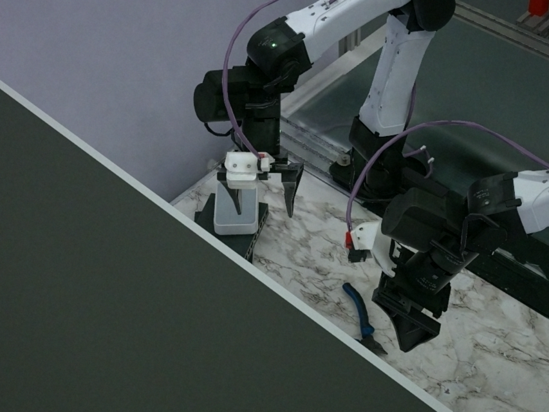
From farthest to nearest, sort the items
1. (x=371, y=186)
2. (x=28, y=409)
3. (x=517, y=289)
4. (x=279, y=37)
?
1. (x=371, y=186)
2. (x=517, y=289)
3. (x=279, y=37)
4. (x=28, y=409)

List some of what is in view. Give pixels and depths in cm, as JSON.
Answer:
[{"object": "pliers", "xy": [349, 290], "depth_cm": 176.6}]

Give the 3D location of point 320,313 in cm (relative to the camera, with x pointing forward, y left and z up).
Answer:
(175.5, -7.2, -16.8)

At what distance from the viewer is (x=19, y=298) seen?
0.95 meters

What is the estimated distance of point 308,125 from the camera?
6.775 feet

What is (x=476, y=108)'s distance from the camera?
81.64 inches

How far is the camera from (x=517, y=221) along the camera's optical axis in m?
1.37

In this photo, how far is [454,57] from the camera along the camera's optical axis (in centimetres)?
218.2

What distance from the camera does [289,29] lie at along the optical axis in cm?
158.0

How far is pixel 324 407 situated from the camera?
62.0 cm

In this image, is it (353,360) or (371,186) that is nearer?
(353,360)

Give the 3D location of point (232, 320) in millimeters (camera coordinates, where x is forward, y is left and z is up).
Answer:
(646, 24, -66)

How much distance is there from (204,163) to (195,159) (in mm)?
33

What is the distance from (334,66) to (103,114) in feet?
1.90

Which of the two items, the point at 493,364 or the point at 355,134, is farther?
the point at 355,134

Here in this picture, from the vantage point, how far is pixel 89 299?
818mm

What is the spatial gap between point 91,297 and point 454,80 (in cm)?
143.5

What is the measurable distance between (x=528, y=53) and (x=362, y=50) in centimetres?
32.2
